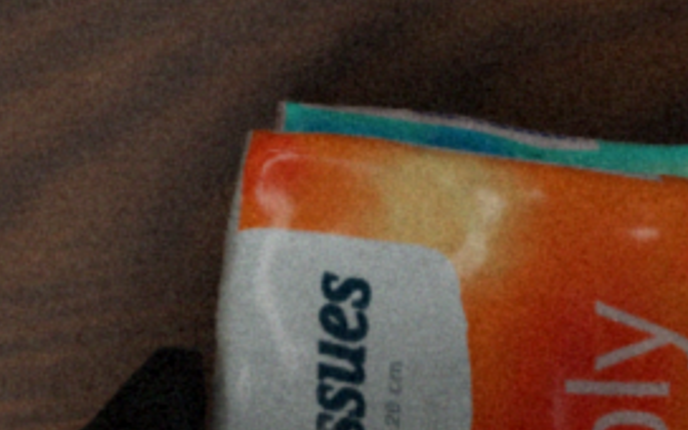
the spot at (593, 102) observed depth = 23.0 cm.
dist the spot at (598, 249) to the spot at (49, 380) = 9.3 cm.
closest to lens, the spot at (577, 122) or the spot at (598, 249) = The spot at (598, 249).
the spot at (49, 380) z-depth = 22.5 cm.
measured depth of the spot at (383, 309) = 15.8 cm.
distance from camera to the spot at (476, 332) = 15.9 cm.
distance from the spot at (476, 332) to the spot at (656, 362) = 1.8 cm.
